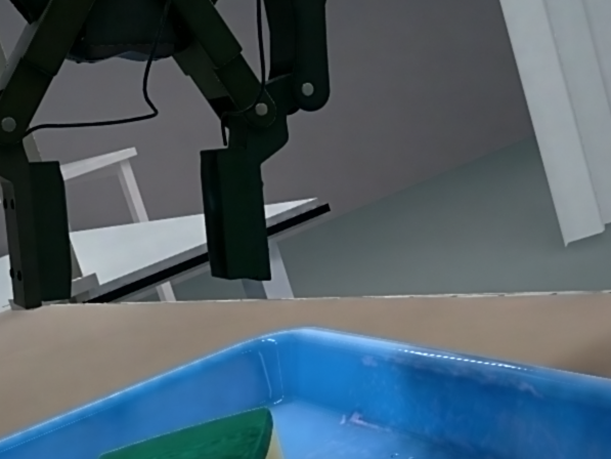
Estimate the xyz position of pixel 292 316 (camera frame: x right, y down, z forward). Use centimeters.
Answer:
(-0.9, 5.6, 77.8)

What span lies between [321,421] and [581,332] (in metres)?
0.127

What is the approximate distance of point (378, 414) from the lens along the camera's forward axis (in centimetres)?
49.3

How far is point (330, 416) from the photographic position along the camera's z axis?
52.9 centimetres

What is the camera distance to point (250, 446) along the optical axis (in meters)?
0.424

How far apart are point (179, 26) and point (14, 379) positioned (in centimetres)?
50.3

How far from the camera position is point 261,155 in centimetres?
42.5

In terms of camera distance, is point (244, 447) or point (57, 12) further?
point (244, 447)

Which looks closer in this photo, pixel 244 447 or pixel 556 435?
pixel 556 435

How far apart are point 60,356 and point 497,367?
533mm

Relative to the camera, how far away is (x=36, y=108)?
0.390 meters

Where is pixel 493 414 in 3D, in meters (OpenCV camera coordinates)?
(0.066, 0.064, 0.414)

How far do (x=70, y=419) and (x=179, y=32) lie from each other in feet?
0.707

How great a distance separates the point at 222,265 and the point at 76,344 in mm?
519

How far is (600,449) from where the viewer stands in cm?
36.1

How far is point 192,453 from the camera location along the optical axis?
0.432 m

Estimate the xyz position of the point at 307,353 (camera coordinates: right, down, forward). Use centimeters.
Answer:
(0.1, 5.8, 55.8)

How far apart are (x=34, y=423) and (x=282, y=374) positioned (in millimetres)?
200

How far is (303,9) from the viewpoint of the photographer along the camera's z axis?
1.396 feet

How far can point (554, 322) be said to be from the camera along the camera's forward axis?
1.896 feet
